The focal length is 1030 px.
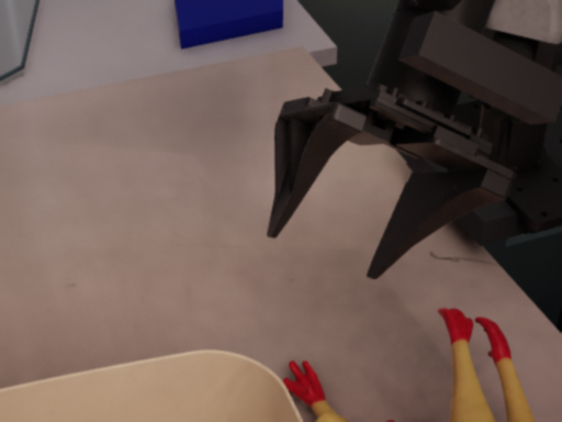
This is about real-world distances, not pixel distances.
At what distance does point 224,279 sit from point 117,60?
427 millimetres

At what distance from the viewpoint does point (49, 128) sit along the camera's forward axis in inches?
44.62

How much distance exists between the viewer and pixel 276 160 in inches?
26.21

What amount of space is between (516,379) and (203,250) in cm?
33.5

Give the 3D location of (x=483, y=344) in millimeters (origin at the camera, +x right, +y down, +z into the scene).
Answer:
(173, 114, 876)

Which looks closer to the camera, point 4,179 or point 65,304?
point 65,304

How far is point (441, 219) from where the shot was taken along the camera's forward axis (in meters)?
0.65

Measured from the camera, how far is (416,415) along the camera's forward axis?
2.665 ft

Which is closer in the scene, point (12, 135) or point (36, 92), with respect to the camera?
point (12, 135)

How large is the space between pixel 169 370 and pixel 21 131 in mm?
545

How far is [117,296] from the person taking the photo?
918 millimetres

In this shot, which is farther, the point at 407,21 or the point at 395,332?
the point at 395,332

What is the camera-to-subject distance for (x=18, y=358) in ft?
2.81

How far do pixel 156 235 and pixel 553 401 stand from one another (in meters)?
0.40

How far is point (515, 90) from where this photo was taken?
0.56 m

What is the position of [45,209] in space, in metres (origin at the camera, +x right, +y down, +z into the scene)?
(-0.233, -0.002, 1.017)

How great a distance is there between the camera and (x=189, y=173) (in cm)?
106.9

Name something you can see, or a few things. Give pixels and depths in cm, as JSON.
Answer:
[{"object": "yellow rubber chicken", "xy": [462, 402], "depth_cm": 70.2}]
